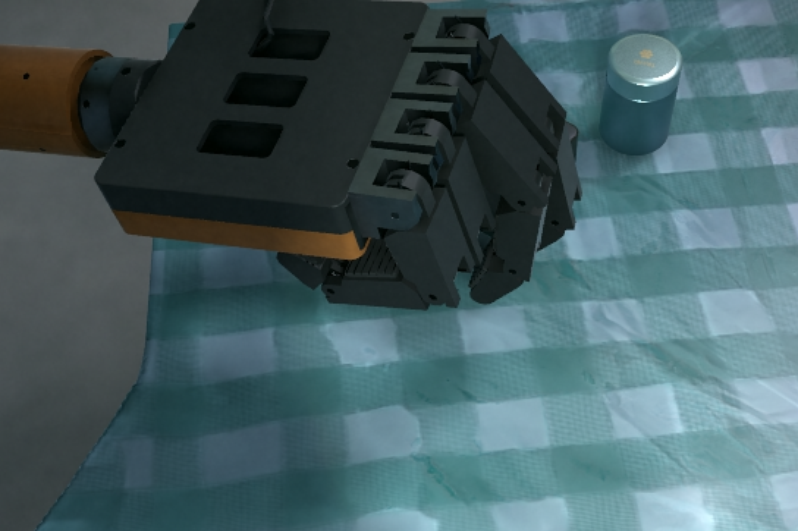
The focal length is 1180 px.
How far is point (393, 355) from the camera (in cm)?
65.5
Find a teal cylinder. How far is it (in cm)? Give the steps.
Location: (624, 128)
Edge pixels: (601, 109), (670, 122)
Span in pixels = sqrt((670 - 601)**2 + (122 - 109)**2) = 70 px
Physical span ~ 4.3 cm
Distance from the camera = focal length * physical span / span in pixels = 1180 * 4.3 / 70 = 72.5 cm
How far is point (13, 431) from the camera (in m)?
1.43
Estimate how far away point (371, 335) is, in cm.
66.3
